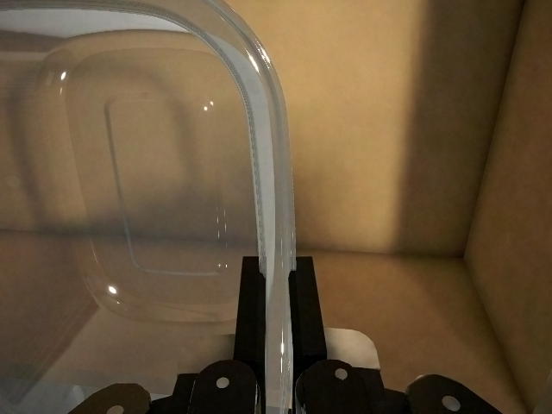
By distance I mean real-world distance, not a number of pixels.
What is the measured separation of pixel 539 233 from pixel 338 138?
0.382 feet

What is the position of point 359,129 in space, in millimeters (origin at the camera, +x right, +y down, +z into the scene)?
(49, -45, 251)

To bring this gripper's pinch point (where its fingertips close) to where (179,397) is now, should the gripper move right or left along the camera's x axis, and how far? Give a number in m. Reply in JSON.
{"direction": "left", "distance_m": 0.020}

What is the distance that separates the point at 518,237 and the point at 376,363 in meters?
0.146

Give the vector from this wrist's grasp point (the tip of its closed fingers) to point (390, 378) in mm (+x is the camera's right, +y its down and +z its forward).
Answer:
(53, 58, 74)

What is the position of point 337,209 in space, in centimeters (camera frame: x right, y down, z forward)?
(4.0, 0.1, 27.8)

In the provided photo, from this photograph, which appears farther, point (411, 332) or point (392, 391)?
point (411, 332)

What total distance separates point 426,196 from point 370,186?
35 mm

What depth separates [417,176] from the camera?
26.0cm

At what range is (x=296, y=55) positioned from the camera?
9.29 inches

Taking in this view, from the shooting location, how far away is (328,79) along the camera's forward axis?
24.0 cm

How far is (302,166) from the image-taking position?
0.267 meters

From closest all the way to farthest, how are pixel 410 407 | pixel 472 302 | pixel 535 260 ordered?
pixel 410 407, pixel 535 260, pixel 472 302

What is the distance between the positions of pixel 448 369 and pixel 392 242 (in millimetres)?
97

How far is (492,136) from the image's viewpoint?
9.57 inches

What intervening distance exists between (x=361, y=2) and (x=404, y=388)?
190 millimetres

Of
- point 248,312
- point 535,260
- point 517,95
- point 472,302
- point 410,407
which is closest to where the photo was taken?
point 410,407

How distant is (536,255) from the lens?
0.186 metres

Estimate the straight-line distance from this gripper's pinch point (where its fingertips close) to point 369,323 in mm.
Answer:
124

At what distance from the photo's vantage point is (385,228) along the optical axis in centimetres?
28.0

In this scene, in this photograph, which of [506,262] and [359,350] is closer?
[359,350]

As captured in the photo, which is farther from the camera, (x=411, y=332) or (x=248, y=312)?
(x=411, y=332)

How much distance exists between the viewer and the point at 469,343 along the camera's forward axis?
8.59 inches

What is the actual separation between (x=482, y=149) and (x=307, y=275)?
181 mm

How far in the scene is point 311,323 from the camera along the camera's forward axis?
0.322 feet

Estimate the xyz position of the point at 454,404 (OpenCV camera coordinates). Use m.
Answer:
(0.031, 0.035, 0.075)

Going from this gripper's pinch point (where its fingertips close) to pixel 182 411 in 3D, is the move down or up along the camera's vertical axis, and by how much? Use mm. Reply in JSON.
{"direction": "down", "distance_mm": 18}
